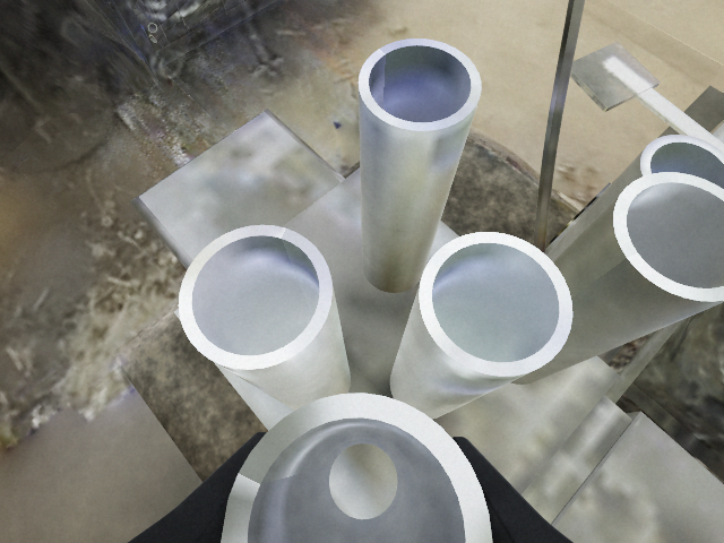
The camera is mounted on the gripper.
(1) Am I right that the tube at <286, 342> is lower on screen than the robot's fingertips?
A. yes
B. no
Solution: B
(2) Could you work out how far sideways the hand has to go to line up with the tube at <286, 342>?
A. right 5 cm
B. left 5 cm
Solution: B
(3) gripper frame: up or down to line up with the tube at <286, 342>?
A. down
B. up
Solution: A
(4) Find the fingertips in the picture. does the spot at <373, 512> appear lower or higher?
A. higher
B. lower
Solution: B
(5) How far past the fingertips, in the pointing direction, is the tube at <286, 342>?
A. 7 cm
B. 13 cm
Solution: B
